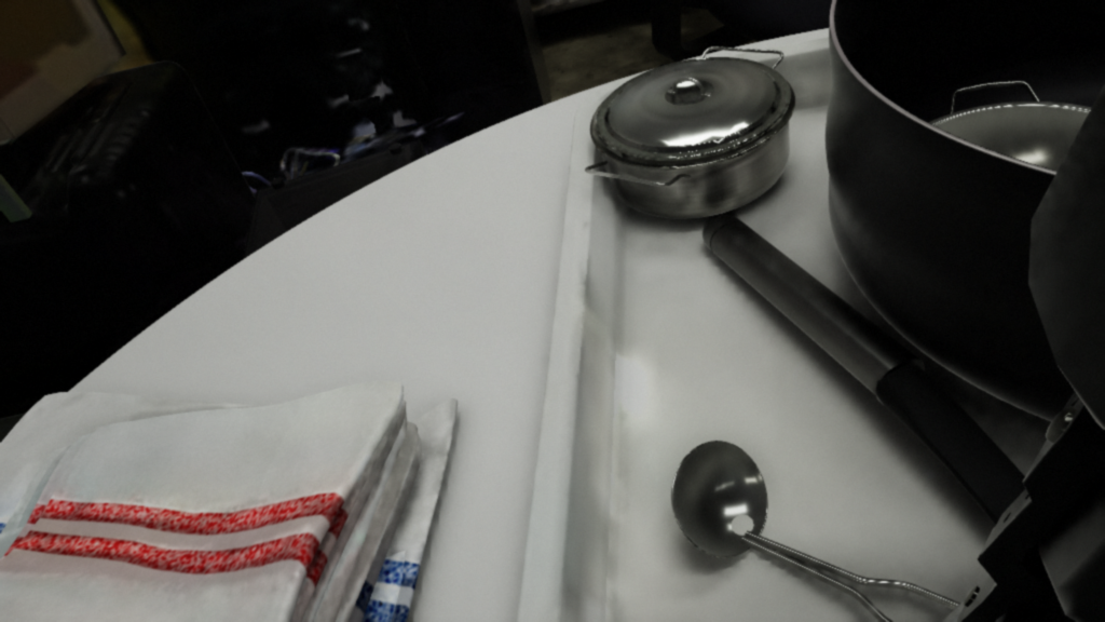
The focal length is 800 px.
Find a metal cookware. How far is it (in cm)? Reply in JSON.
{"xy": [669, 125], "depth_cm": 36.4}
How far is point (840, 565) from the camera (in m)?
0.24
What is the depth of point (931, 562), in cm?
23.5
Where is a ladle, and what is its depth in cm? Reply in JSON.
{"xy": [708, 496], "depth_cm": 26.2}
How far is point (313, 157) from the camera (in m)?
1.50
